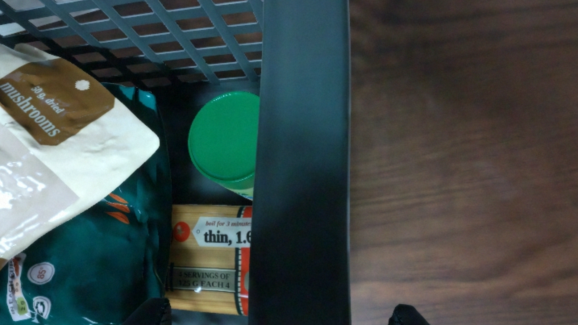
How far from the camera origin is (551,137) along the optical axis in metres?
0.34

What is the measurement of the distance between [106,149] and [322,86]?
0.22 meters

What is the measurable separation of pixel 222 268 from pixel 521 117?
0.27 meters

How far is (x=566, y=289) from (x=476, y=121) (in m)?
0.14

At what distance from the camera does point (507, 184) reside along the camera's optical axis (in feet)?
1.11

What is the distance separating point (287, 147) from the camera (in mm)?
96

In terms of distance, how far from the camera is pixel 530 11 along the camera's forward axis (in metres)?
0.37

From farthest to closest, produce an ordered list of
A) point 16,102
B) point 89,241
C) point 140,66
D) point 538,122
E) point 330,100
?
point 140,66 → point 538,122 → point 89,241 → point 16,102 → point 330,100

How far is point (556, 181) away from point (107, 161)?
1.071ft

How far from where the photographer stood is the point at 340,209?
0.09 meters

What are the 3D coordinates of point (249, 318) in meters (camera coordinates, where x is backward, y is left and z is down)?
(-0.088, 0.008, 0.032)

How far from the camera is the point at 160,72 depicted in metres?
0.37

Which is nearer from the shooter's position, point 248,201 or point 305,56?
point 305,56

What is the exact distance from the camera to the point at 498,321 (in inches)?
12.49

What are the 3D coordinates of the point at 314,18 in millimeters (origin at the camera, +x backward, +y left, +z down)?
(-102, -6, -34)

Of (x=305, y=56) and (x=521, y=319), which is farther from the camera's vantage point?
(x=521, y=319)

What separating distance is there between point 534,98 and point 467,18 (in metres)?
0.09

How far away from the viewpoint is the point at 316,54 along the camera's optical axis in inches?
3.92

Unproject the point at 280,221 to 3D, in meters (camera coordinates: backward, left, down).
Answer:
(-0.092, 0.002, 0.013)

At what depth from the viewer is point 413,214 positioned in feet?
1.16

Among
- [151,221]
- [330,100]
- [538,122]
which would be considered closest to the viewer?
[330,100]

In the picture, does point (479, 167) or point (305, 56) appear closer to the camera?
point (305, 56)

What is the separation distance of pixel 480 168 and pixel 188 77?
293 mm
